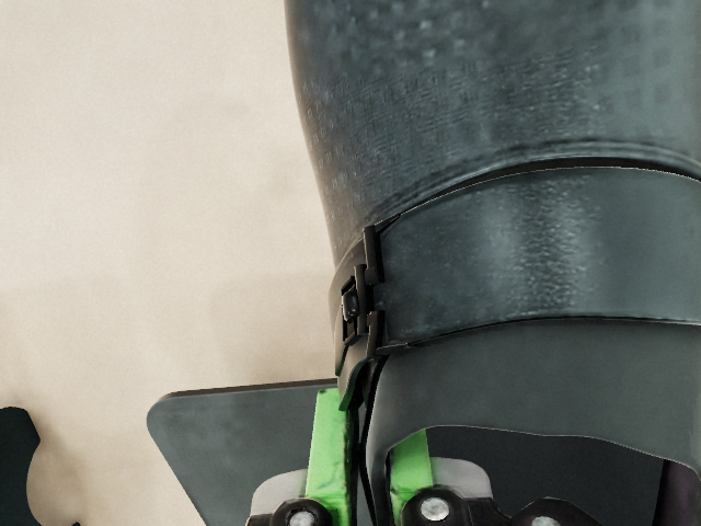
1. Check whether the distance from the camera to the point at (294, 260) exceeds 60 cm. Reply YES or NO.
NO
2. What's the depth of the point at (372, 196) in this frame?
0.118 m from the camera.
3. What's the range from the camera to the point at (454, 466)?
Estimated at 0.123 m.
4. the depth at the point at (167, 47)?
It's 0.342 m away.
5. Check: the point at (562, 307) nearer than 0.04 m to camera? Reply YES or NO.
NO
